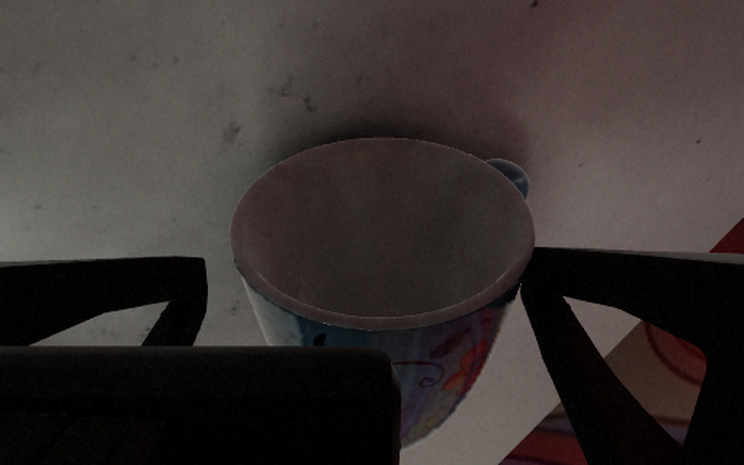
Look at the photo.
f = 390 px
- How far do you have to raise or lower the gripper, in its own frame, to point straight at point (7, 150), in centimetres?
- up 3.3 cm
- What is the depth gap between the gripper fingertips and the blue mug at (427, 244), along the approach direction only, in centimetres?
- about 4.3 cm
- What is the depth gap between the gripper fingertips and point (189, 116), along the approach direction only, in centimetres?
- about 3.1 cm
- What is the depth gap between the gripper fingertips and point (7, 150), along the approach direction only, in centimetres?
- about 1.8 cm
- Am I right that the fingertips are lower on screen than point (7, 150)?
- yes
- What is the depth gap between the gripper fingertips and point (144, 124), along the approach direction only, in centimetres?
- about 2.7 cm
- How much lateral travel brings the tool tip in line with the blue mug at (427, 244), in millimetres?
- right 25 mm
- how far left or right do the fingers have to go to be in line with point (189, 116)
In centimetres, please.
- left 5.6 cm
